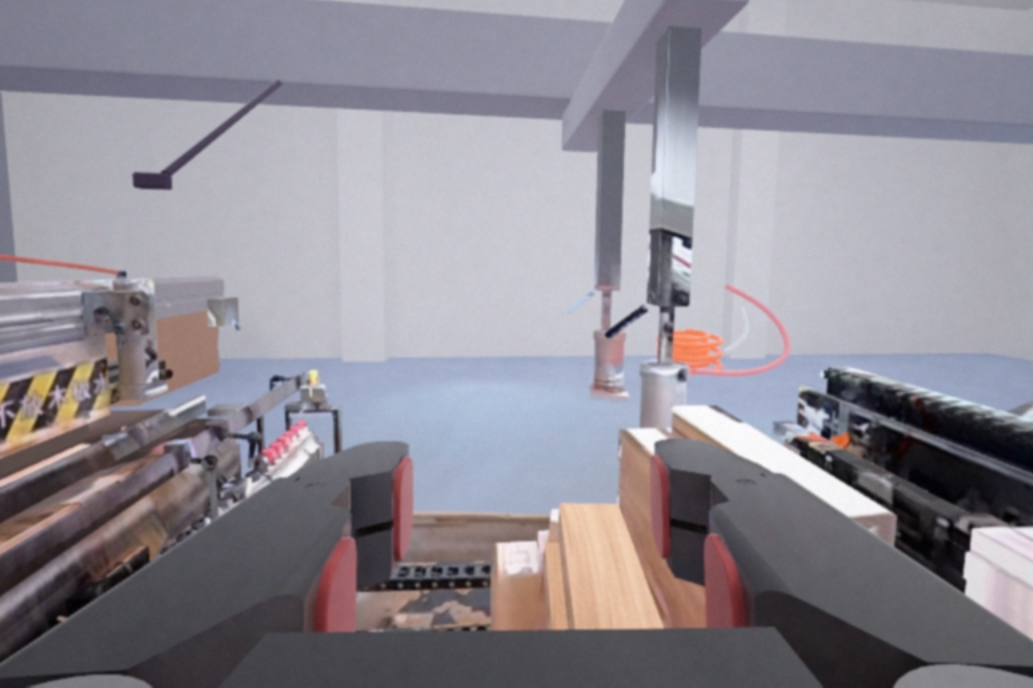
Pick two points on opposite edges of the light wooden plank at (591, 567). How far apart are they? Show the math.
Physical span ≈ 4.5 cm
Edges: (562, 571), (639, 563)
Apparent span = √((639 - 562)² + (571 - 563)²) = 77 px
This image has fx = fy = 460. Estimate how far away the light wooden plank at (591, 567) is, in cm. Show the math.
Distance from the camera = focal length × physical span / apparent span = 460 × 4.5 / 77 = 26.9 cm
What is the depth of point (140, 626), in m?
0.075
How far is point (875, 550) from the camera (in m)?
0.099
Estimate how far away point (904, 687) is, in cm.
6.1
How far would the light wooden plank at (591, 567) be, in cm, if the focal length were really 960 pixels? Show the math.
Distance from the camera = focal length × physical span / apparent span = 960 × 4.5 / 77 = 56.1 cm
